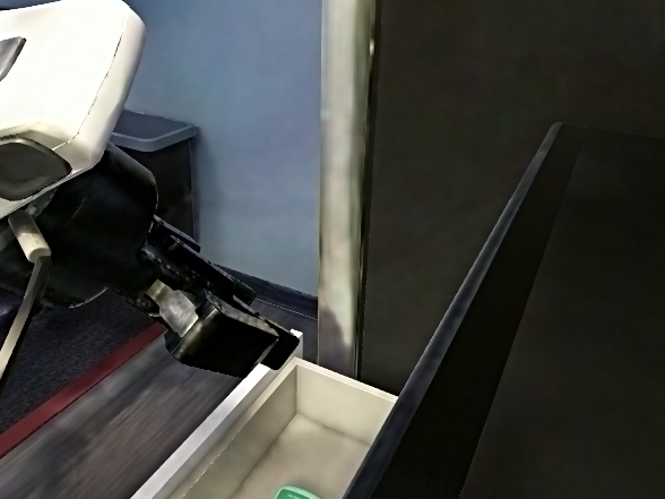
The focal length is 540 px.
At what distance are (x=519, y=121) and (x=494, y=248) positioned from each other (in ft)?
1.06

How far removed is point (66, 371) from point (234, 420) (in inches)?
55.10

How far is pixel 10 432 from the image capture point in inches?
65.23

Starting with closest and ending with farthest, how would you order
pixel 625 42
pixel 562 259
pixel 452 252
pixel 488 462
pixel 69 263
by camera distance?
pixel 488 462
pixel 69 263
pixel 562 259
pixel 625 42
pixel 452 252

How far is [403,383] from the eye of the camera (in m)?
0.78

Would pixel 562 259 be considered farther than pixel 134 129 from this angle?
No

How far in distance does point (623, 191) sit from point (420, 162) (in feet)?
0.99

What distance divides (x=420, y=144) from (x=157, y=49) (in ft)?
5.30

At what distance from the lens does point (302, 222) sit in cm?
195.3

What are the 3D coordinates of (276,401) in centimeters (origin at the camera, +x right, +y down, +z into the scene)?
(-7.6, 20.5, 77.6)

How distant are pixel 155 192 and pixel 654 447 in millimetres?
210

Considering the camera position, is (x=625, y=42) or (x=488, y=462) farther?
(x=625, y=42)

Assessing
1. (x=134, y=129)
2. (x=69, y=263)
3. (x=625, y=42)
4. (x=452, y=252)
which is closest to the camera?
(x=69, y=263)

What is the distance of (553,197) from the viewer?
0.33m

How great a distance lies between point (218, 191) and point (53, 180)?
1.96m

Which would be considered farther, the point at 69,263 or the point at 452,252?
the point at 452,252

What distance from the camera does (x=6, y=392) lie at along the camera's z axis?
1794 millimetres

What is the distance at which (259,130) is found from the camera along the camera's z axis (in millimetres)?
1864

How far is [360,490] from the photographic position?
154 mm

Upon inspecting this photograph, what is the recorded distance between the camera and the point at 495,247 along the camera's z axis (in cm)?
27.0

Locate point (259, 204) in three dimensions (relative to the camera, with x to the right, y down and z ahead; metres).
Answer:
(-0.266, -0.174, 2.012)

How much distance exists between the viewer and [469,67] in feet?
1.78

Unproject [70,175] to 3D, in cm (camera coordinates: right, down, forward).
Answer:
(-8.0, -2.3, 16.8)
